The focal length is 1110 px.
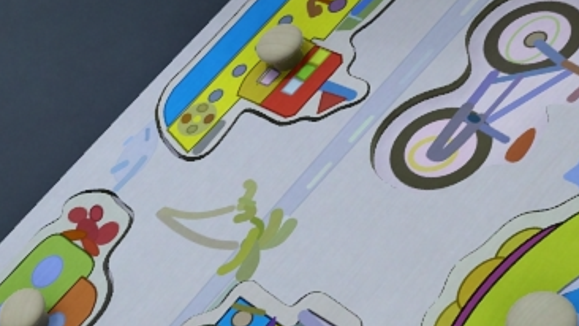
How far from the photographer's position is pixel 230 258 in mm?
272

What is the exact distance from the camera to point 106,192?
309 mm

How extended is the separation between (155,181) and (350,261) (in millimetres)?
70

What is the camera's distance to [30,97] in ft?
1.207

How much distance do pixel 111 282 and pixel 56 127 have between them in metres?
0.082

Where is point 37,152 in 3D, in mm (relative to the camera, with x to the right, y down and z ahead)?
(-80, -3, 347)

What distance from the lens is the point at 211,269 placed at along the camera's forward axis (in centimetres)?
27.3

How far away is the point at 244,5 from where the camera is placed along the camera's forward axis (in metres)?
0.336

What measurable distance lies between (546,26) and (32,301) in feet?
0.483

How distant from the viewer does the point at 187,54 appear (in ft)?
1.088

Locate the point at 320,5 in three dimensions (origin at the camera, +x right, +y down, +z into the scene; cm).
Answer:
(0.9, -4.5, 32.1)

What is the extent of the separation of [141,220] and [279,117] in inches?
1.81

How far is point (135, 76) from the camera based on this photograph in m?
0.351

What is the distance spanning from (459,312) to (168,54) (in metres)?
0.152

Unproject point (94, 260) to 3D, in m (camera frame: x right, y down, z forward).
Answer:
(-0.052, 0.026, 0.291)

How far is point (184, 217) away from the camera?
0.945ft

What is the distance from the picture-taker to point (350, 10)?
1.030ft

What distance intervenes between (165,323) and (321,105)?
72mm
